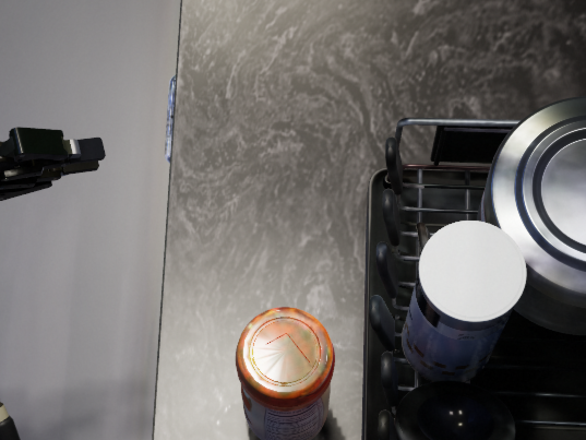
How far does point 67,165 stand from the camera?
1.42 metres

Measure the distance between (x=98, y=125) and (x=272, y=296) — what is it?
3.539 ft

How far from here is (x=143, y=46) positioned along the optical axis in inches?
92.03

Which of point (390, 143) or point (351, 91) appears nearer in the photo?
point (390, 143)

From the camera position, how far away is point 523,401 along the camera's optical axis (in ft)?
4.00

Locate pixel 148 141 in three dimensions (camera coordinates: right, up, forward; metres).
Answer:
(-0.228, 0.124, 2.275)

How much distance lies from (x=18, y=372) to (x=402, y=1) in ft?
3.32

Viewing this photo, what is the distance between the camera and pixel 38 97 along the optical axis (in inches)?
90.68

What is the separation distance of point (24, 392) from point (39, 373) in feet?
0.12

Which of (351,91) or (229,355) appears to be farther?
(351,91)

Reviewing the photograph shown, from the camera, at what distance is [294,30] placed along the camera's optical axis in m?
1.37

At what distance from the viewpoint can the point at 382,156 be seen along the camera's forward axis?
51.97 inches

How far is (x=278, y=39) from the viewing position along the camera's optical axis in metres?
1.36

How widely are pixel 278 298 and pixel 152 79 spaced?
110.8 cm

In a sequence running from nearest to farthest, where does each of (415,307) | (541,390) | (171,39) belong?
(415,307) < (541,390) < (171,39)

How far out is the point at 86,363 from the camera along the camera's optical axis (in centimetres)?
214.0

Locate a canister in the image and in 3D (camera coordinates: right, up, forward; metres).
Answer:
[479,288], at (0.131, -0.048, 1.013)

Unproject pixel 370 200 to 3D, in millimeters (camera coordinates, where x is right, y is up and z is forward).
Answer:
(67, 17, 1256)
